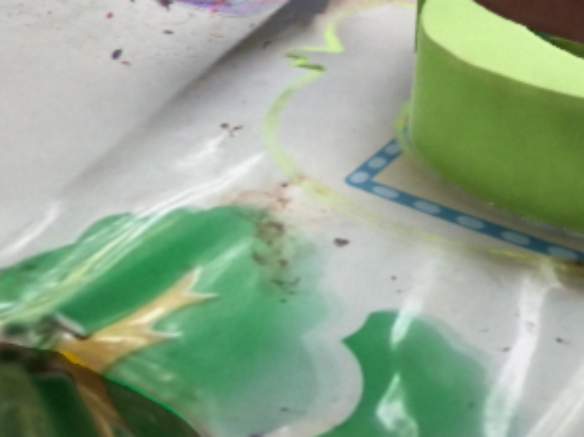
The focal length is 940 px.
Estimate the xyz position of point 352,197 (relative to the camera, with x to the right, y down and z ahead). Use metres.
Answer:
(0.018, -0.006, 0.273)

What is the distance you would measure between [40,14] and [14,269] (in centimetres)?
15.3

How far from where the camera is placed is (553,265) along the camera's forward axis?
24.9cm

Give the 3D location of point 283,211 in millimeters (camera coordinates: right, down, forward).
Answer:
(-2, -2, 264)

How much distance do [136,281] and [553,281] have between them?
10.6 cm

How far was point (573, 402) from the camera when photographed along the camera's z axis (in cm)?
20.4

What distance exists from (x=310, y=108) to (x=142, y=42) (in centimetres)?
7.4

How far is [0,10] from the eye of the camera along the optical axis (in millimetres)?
363

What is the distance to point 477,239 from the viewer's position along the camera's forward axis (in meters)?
0.258

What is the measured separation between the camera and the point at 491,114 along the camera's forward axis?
258mm

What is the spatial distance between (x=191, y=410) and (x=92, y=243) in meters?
0.064

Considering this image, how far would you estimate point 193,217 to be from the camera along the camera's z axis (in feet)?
0.855

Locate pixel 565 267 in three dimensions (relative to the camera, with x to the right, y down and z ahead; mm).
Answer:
(73, 13, 248)

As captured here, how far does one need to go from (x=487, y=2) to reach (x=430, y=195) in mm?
109

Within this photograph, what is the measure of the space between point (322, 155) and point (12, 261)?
0.318ft

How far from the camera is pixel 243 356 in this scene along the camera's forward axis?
217mm

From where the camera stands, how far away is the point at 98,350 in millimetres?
216

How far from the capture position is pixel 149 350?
218 mm
